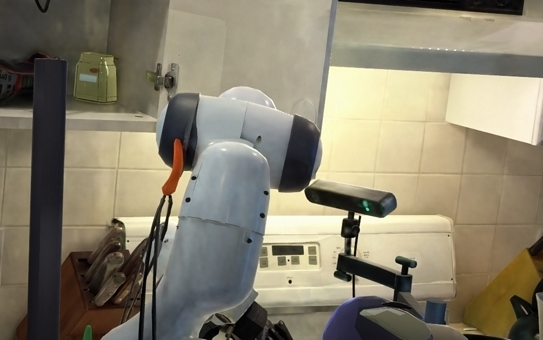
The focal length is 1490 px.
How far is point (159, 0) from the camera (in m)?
2.56
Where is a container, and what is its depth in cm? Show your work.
Position in the image: (88, 71)
Opposite edges: (75, 76), (116, 79)
Size in the image = sqrt((116 - 75)**2 + (79 - 76)**2) = 41 px
Actual size ~ 7.4 cm
Distance from the camera = focal length * actual size / size in the image = 1490 * 7.4 / 41 = 268.9 cm
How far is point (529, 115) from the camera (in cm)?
292.9
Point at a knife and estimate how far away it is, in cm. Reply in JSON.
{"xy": [110, 286], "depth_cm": 249.4}
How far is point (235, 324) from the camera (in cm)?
238.2
